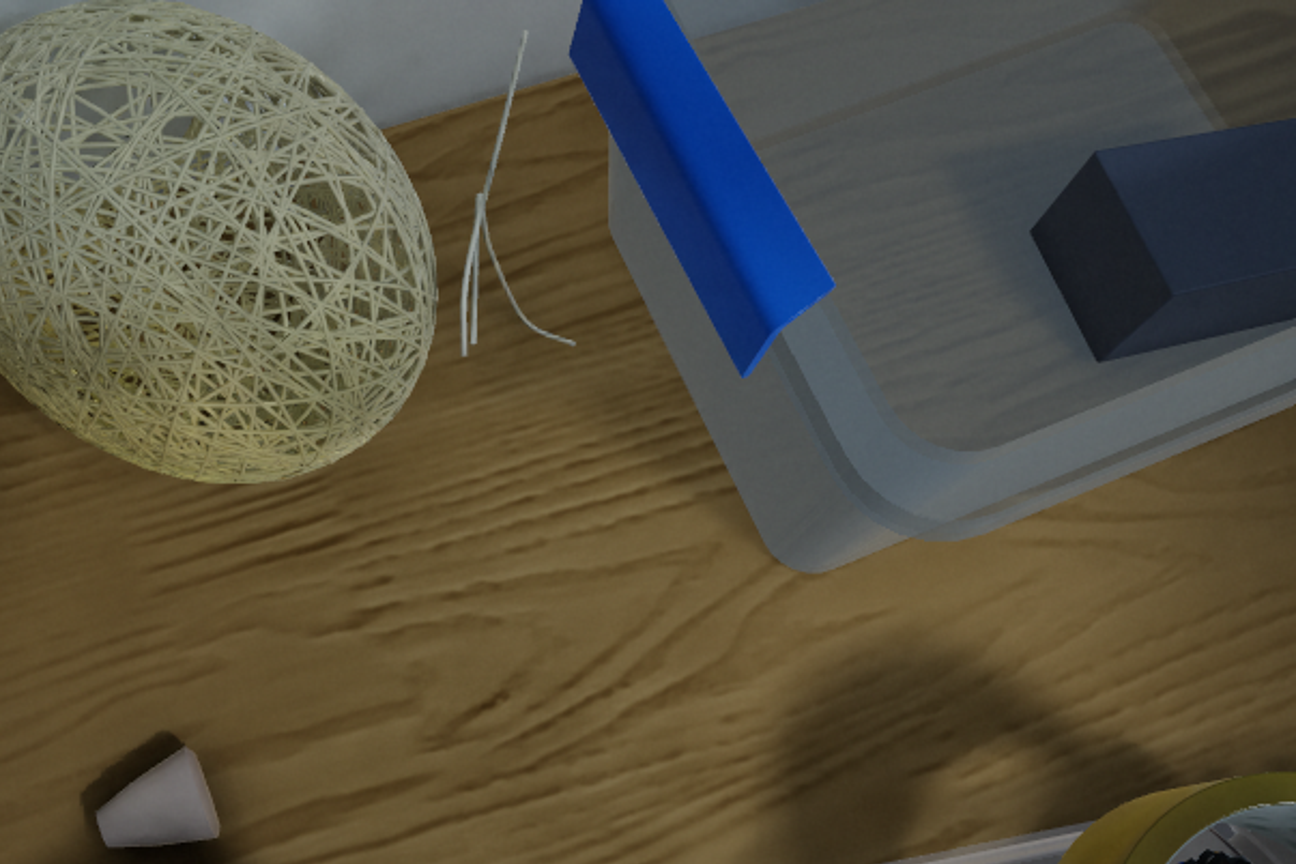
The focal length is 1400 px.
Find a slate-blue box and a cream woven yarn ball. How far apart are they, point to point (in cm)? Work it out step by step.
Slate-blue box: pixel (1198, 207), depth: about 39.4 cm
Cream woven yarn ball: pixel (76, 26), depth: about 31.6 cm
Gap across the image: about 29.4 cm
Depth gap = 39.4 - 31.6 = 7.8 cm
Distance = sqrt(gap across the image^2 + depth gap^2) = sqrt(29.4^2 + 7.8^2) = 30.4 cm
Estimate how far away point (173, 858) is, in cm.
38.3
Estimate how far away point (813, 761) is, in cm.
39.5
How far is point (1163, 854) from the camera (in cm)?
30.1
